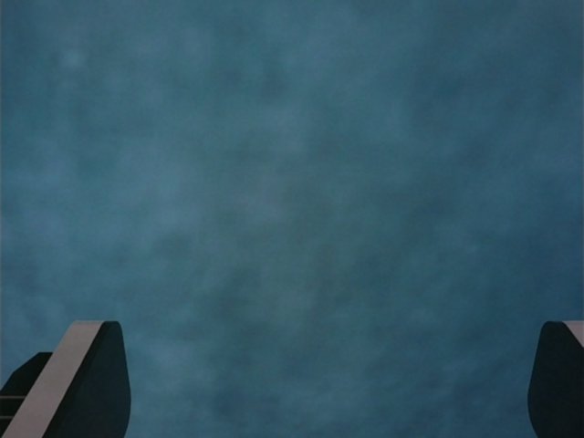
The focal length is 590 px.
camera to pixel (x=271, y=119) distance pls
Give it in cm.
Maybe 17.0 cm.
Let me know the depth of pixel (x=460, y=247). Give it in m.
Roughly 0.187 m from the viewpoint.
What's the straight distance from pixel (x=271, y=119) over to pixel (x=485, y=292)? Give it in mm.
They're about 91 mm apart.
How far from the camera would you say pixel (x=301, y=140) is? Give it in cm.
Its depth is about 17.2 cm.
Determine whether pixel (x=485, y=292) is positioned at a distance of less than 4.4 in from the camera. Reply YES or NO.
NO
